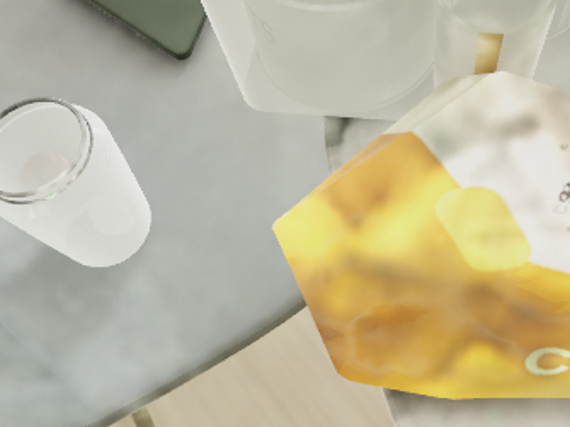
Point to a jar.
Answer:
(24,159)

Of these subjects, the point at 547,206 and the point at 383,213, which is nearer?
the point at 547,206

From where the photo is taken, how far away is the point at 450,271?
227mm

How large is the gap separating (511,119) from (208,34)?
51.6 centimetres

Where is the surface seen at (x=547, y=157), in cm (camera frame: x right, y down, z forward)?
(7.8, -1.7, 21.2)

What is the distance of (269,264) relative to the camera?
1.880 ft

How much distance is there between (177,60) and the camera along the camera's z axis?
2.254ft

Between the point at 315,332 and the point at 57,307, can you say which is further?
the point at 315,332

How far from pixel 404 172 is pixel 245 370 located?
833 millimetres

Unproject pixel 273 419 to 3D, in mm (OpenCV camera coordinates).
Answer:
(-15, 276, 994)

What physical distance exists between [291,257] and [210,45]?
475 millimetres

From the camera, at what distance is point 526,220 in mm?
216

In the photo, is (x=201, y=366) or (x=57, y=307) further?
(x=57, y=307)

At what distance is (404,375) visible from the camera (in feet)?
0.783

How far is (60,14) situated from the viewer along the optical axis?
0.720 m

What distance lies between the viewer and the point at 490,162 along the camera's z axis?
221 mm

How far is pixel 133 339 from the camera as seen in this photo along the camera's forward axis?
569mm

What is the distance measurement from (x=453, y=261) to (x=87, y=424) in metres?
0.359
